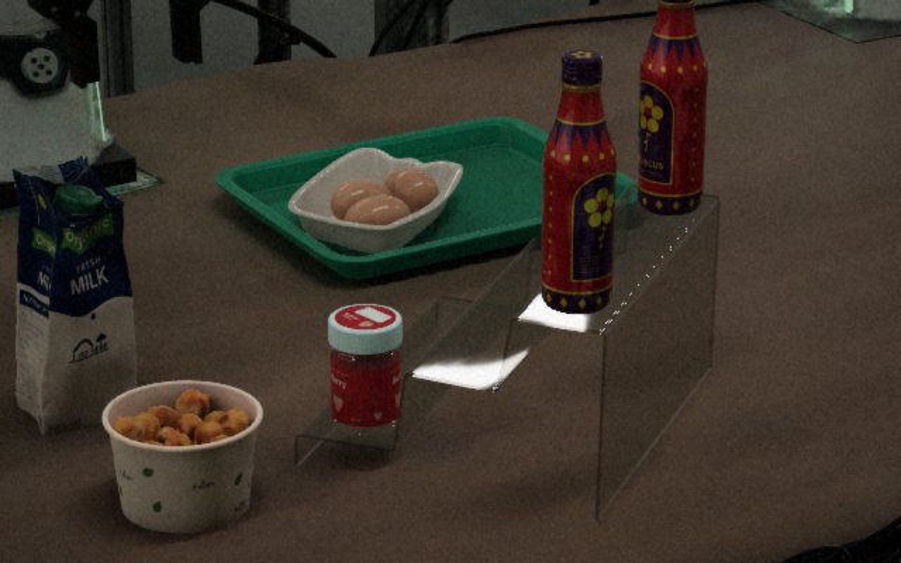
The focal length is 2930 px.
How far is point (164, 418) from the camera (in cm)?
213.3
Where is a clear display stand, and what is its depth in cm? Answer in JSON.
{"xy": [642, 379], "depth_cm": 216.2}
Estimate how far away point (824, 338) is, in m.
2.412
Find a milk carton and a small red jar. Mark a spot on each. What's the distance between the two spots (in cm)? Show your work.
Milk carton: pixel (90, 297), depth: about 220.3 cm
Small red jar: pixel (363, 406), depth: about 216.2 cm
Gap across the image: about 22.1 cm
Depth gap = 220.3 - 216.2 = 4.1 cm
Total distance = sqrt(gap across the image^2 + depth gap^2) = sqrt(22.1^2 + 4.1^2) = 22.5 cm
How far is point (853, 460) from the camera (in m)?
2.202
